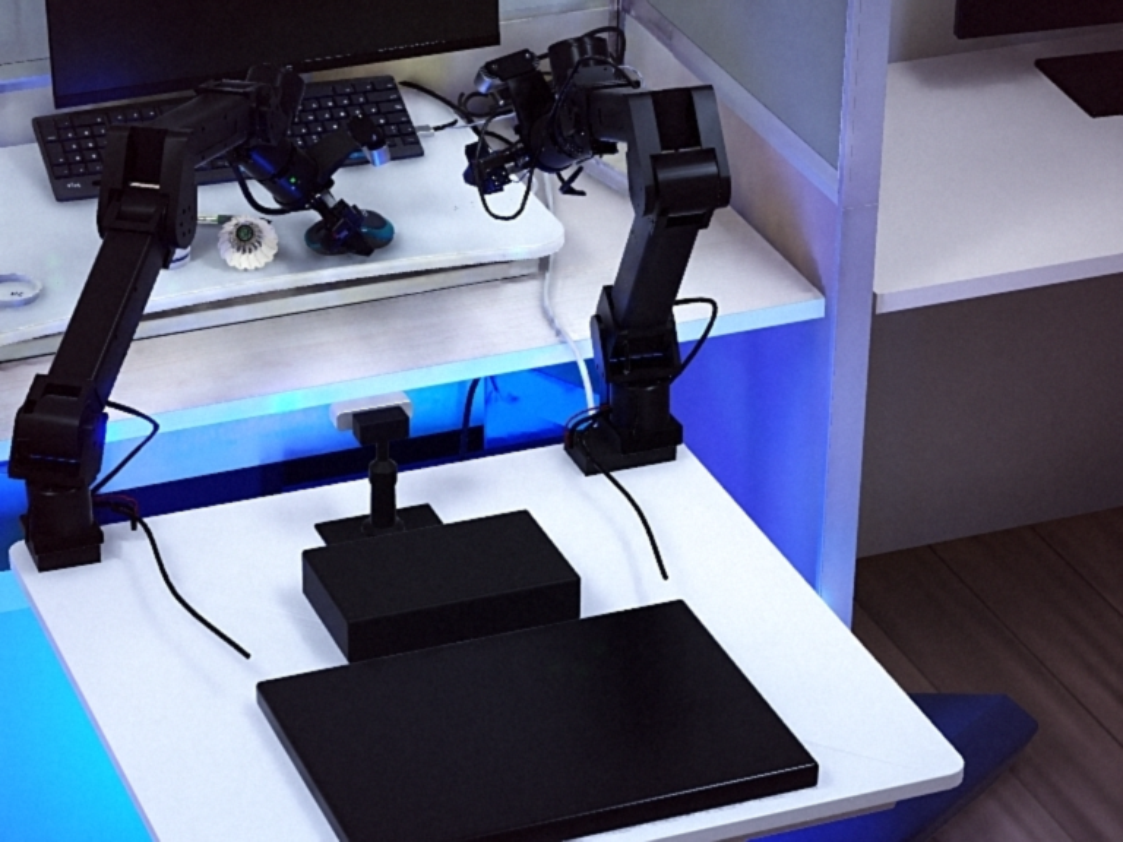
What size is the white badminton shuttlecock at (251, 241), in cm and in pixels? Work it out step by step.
True size: about 6.3 cm
Edge pixels: (219, 241), (277, 241)
Size in the image = 277 - 219 = 58 px
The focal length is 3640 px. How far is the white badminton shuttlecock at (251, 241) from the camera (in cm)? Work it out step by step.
Depth = focal length * true size / size in the image = 3640 * 6.3 / 58 = 395.4 cm
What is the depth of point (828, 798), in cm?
315.9
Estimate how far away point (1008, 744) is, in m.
4.480
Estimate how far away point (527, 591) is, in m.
3.372
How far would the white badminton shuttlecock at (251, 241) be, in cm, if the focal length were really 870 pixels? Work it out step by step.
Depth = focal length * true size / size in the image = 870 * 6.3 / 58 = 94.5 cm
